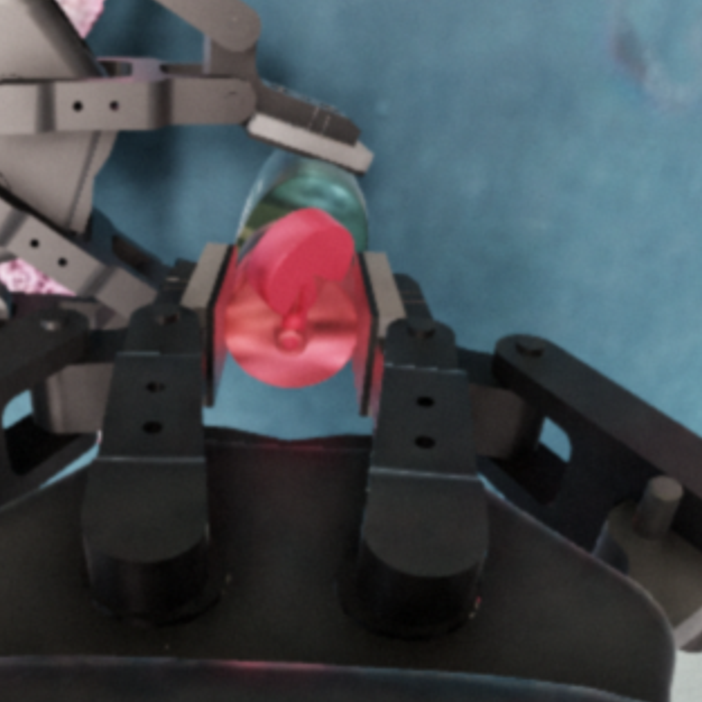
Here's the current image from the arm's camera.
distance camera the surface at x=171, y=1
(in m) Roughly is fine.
0.14 meters from the camera.
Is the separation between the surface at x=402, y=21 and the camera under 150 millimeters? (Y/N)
N.
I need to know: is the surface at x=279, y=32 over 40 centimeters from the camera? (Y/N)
N.
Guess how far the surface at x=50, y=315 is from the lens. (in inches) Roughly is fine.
Around 4 inches.
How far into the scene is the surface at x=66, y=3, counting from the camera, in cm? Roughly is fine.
19 centimeters or so.
